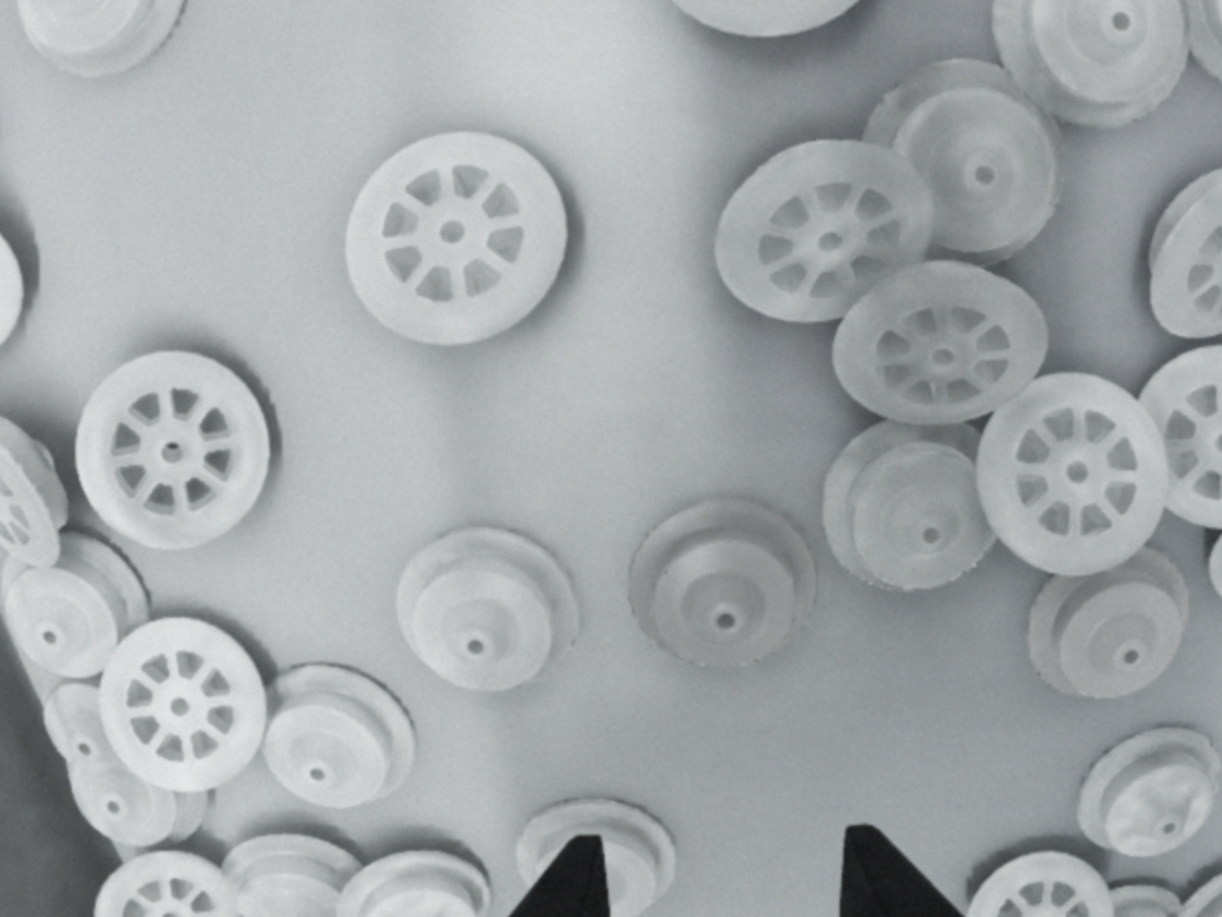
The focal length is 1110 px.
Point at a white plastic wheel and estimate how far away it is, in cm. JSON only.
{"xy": [737, 568], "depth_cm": 15.6}
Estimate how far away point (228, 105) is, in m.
0.137
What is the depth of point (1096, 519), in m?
0.149
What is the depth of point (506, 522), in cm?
16.2
